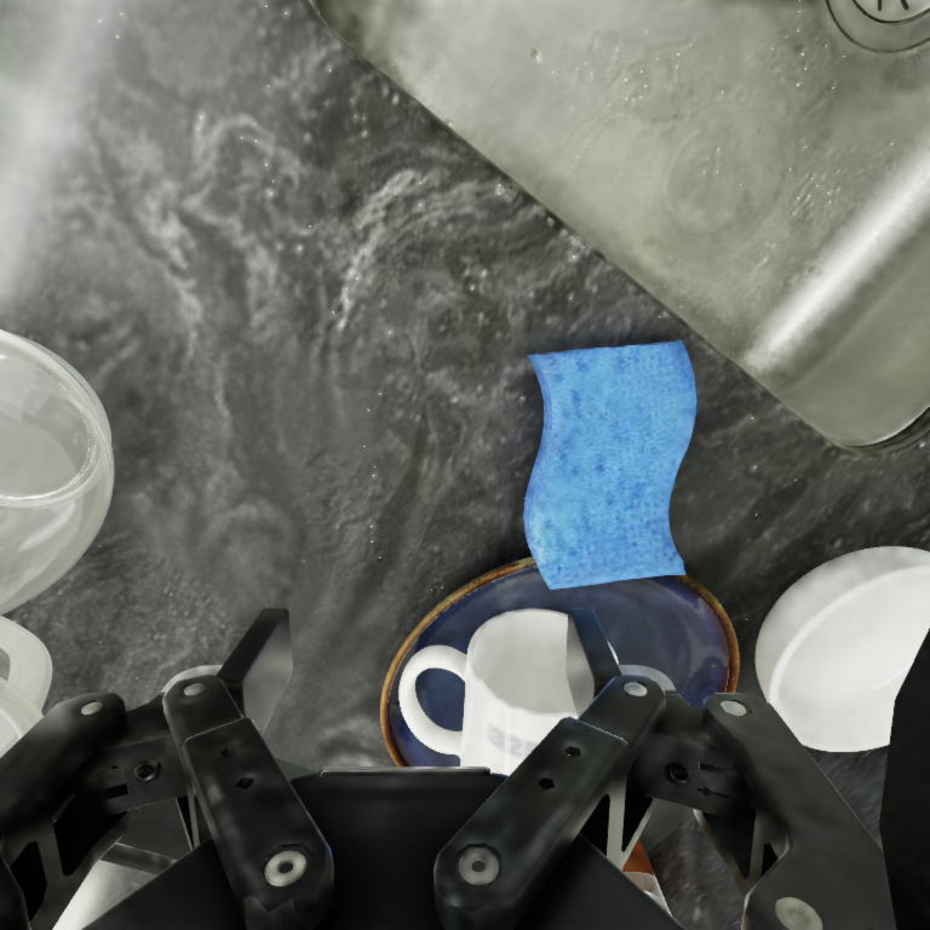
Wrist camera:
Please tell me how far I should go up or down in the tool frame to center on the blue sponge.
=> up: 17 mm
If we only count the gripper's forward direction, how far is the blue sponge from the fingertips?
=> about 100 mm
Nearest to the fingers out of the point at 302,309 and the point at 533,166?
=> the point at 302,309
If I wanted my jaws lined up with the blue sponge, how far would I slide sideways?
=> right: 70 mm
Is the point at 893,453 positioned to the left or right of the gripper in this frame?
=> right
In the tool frame, what's the up/down move from the current aim to the point at 893,453?
=> up: 23 mm
